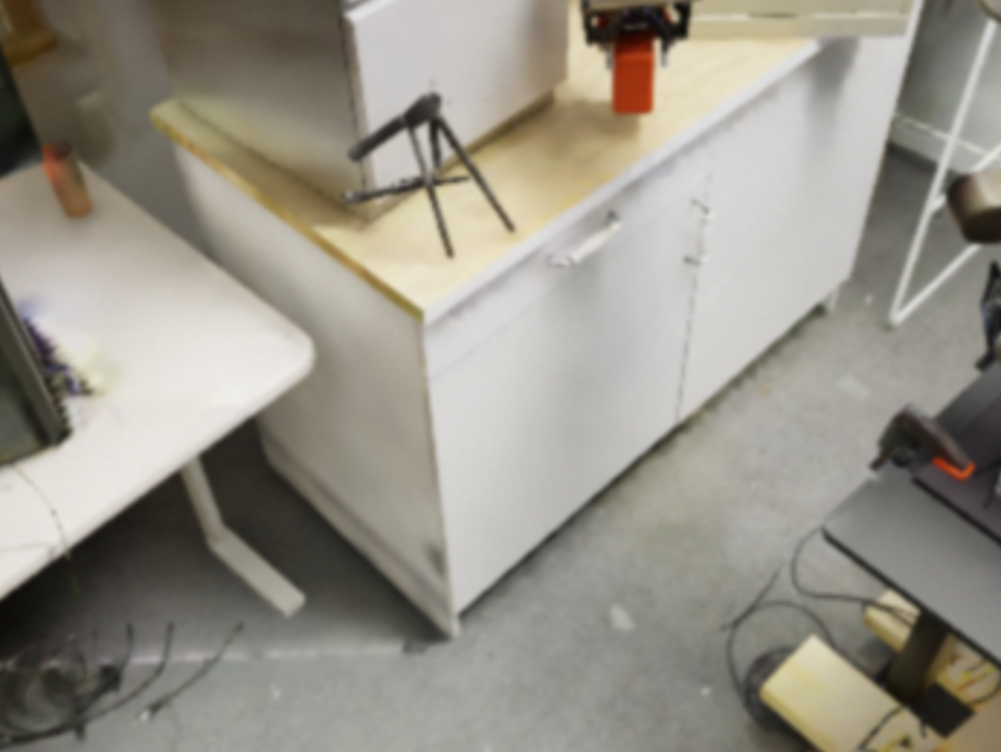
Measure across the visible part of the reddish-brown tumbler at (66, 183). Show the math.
Physical span ≈ 12.5 cm
Edges: (53, 142), (78, 217)
Apparent span = √((78 - 53)² + (217 - 142)²) = 79 px
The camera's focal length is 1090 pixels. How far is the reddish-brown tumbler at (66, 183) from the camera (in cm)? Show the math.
Depth = focal length × physical span / apparent span = 1090 × 12.5 / 79 = 172.5 cm
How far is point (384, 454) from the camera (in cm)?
175.9
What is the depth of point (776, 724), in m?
1.857
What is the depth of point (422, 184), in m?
1.337
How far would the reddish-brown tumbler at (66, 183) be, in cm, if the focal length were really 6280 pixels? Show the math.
Depth = focal length × physical span / apparent span = 6280 × 12.5 / 79 = 993.7 cm
